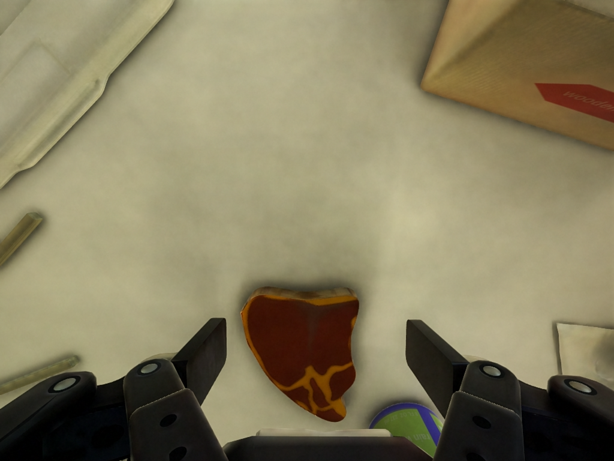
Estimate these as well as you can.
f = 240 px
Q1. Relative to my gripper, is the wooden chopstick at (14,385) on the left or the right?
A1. Left.

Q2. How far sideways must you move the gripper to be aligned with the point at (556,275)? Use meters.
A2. 0.144 m to the right.

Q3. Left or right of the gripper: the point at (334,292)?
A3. Right.

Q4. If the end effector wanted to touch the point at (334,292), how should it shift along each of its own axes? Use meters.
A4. 0.012 m to the right, 0.016 m up and 0.008 m forward.

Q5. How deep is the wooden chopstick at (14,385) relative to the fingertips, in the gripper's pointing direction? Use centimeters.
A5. 1.3 cm.

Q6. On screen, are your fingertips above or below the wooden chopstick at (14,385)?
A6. Above.

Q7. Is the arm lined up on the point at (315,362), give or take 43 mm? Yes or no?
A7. Yes.

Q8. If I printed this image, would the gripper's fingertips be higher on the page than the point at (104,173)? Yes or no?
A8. No.

